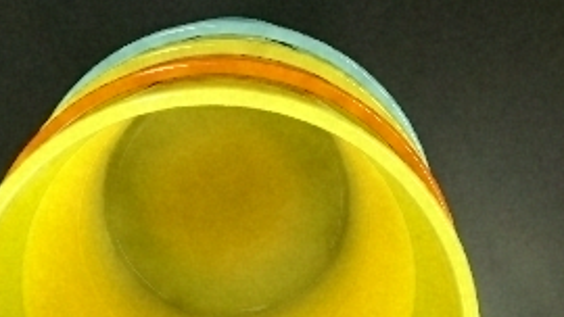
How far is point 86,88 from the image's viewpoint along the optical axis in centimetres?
22.2

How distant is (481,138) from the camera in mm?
333

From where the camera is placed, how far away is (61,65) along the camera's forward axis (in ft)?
1.07

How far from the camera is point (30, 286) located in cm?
22.1

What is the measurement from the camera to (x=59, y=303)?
0.23 metres

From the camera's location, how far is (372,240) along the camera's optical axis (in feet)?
0.82

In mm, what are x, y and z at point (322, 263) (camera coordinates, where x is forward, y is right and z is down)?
(272, 8, 22)

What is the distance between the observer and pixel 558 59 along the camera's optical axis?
0.33 metres

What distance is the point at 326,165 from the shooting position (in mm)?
267

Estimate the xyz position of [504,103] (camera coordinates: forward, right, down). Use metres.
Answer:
(0.331, 0.055, -0.014)

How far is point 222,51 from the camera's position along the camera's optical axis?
0.725 feet
